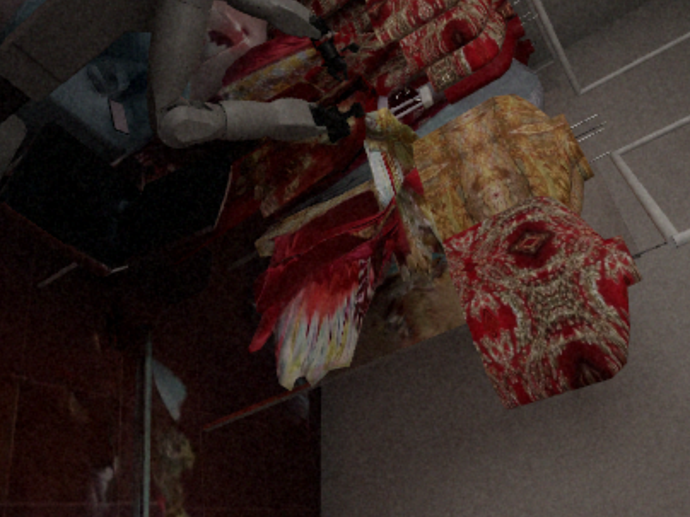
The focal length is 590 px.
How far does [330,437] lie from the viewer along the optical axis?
326.5 cm

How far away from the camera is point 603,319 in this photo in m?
1.22

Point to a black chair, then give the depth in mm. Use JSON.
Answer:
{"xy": [77, 202], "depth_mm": 1968}

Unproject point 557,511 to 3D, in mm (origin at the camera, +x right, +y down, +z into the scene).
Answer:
(860, 1022, 2349)

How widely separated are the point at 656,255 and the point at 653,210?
5.473ft

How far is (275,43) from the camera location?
2285mm

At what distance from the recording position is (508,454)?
260.1 cm

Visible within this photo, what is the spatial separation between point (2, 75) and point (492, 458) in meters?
2.36

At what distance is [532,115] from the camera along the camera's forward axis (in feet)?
4.84

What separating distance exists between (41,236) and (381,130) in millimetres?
1085

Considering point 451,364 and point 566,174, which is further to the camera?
point 451,364

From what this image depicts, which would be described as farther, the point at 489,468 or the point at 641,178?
the point at 641,178

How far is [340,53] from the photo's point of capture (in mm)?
2132

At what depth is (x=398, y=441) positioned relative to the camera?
298.5 centimetres

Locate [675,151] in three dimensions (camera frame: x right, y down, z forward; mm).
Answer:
(1690, -551, 2941)

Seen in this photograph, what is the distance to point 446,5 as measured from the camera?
71.47 inches

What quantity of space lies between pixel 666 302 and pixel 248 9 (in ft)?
6.90

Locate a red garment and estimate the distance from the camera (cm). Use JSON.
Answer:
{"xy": [327, 311], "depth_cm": 164.8}

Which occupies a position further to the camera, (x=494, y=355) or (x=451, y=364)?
(x=451, y=364)
